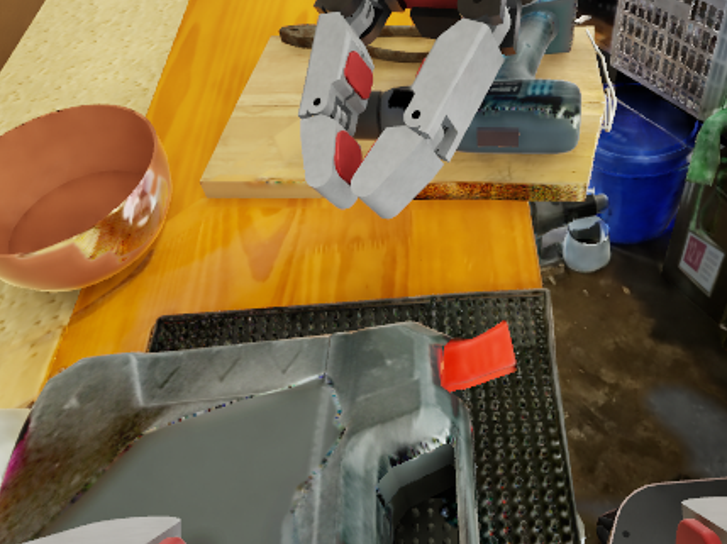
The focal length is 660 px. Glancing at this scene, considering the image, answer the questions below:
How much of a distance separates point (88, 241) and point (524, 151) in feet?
1.16

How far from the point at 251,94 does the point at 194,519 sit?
0.51 meters

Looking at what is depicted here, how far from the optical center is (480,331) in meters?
0.48

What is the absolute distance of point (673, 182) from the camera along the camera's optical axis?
63.64 inches

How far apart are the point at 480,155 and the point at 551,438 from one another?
0.28 meters

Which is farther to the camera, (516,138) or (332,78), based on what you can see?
(516,138)

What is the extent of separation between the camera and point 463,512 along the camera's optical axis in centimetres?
28.6

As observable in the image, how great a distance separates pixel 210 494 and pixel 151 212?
31.7 centimetres

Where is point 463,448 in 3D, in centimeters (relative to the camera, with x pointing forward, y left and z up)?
(31.6, -5.0, -8.7)

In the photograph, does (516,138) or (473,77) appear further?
(516,138)

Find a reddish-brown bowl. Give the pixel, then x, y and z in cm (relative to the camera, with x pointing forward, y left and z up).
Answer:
(100, 199), at (65.6, 24.1, 6.4)

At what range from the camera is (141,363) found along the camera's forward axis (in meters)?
0.40

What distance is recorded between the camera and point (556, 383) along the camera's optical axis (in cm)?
43.1

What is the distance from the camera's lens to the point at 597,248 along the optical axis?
1722mm

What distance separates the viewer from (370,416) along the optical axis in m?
0.33

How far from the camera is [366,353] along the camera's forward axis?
1.189 ft

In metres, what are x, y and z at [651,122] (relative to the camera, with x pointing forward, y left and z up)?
(1.605, -0.706, 0.360)

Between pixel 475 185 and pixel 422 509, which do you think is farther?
pixel 475 185
